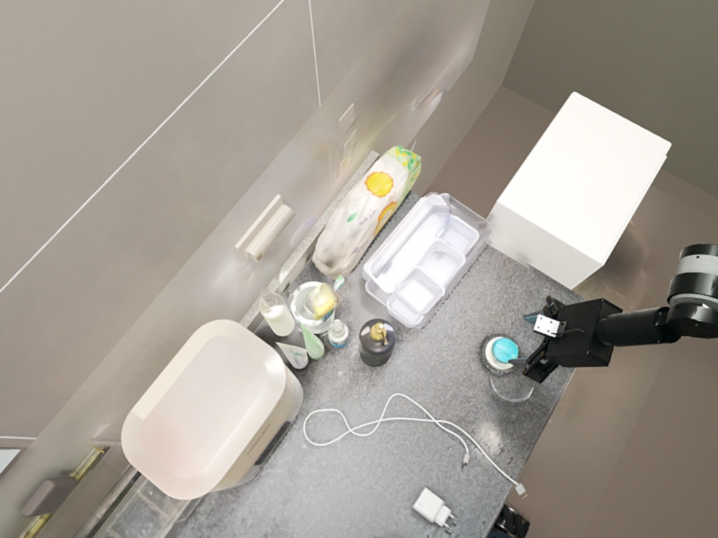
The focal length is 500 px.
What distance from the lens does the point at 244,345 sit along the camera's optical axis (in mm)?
757

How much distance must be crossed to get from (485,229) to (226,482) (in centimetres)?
72.8

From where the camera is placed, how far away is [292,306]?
98.1 centimetres

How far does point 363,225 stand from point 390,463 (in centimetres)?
47.4

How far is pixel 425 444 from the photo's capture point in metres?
0.998

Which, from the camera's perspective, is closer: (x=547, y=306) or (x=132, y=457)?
(x=132, y=457)

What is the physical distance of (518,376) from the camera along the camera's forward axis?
41.13 inches

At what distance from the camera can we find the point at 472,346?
3.497ft

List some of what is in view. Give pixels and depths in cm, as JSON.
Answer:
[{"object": "white charger plug", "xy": [438, 511], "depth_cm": 93.6}, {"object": "round scrubber", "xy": [497, 342], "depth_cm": 102.0}, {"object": "green tube", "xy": [312, 344], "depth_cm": 94.2}, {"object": "small white tub", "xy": [407, 289], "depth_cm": 105.8}, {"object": "wrapped plastic pack", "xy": [340, 231], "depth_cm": 103.6}, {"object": "cream sterilizer appliance", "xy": [278, 434], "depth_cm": 90.9}]

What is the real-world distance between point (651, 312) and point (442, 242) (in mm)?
489

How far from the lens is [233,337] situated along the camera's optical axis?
2.497ft

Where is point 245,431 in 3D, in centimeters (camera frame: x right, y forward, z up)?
(-16.2, 71.7, -23.1)

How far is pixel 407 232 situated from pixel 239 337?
0.472 metres

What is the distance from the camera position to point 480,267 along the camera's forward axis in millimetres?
1128

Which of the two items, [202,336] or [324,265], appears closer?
[202,336]

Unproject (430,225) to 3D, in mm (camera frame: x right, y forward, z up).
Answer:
(162, 1133, 99)

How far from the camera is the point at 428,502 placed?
0.941 metres

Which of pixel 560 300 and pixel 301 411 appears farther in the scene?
pixel 560 300
